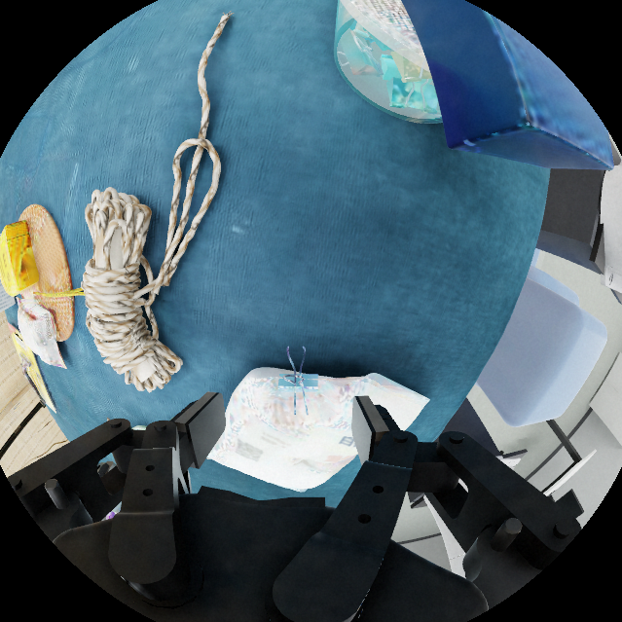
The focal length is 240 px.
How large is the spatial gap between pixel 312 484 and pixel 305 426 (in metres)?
0.097

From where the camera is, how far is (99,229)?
9.9cm

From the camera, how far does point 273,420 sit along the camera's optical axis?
16.1 centimetres

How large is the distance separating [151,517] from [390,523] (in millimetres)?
43

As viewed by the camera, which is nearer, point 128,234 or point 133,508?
point 133,508

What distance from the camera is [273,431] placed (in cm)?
16.1

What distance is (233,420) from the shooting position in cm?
16.4

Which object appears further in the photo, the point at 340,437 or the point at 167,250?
the point at 340,437

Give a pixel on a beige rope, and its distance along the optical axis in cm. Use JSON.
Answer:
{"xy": [188, 198], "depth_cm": 12.1}

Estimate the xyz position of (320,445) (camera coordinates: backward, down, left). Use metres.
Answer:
(-0.166, 0.104, -0.008)

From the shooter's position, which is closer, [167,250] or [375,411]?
[375,411]

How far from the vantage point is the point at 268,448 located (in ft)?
0.545

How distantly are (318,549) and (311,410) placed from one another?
0.146 m

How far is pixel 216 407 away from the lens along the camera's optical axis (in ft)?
0.333

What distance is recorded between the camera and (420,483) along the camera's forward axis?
5.8 centimetres

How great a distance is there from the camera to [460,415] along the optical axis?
38.9 cm

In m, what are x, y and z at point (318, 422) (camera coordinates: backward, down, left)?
(-0.161, 0.081, -0.006)

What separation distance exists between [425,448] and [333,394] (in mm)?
93
